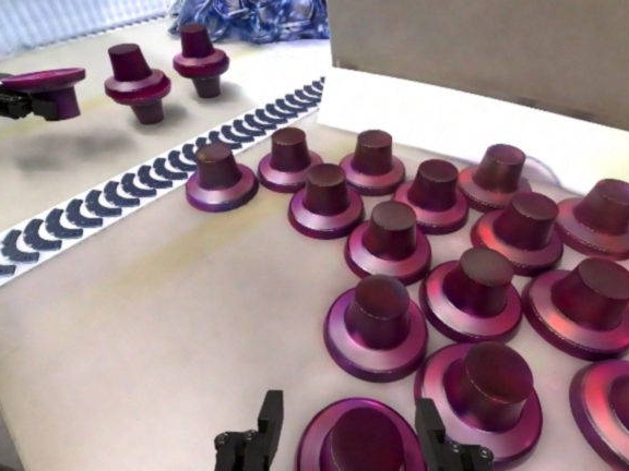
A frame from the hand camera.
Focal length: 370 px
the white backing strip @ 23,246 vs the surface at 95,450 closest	the surface at 95,450
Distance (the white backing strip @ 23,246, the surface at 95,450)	22 centimeters
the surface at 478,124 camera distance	40 centimeters
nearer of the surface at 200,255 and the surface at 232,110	the surface at 200,255
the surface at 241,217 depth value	37 centimeters
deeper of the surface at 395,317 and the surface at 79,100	the surface at 79,100
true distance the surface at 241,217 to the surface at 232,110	23 centimeters
